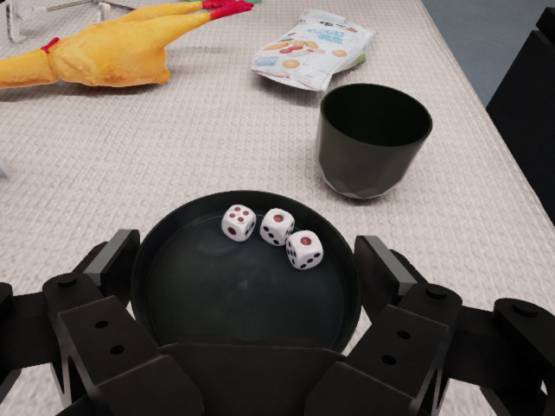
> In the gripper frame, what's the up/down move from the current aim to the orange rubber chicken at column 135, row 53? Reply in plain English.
In the gripper frame, the orange rubber chicken's up/down displacement from the approach line is 9 centimetres up.
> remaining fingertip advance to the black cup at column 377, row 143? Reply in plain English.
The forward distance from the fingertips along the tool axis to the black cup is 18 centimetres.
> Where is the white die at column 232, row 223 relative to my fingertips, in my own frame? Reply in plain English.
The arm brings its fingertips to the white die at column 232, row 223 by translating the gripper 1 centimetre left, 1 centimetre up and 1 centimetre forward.
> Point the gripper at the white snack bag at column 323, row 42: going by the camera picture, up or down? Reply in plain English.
To line up on the white snack bag, the camera view shows the gripper should go up.
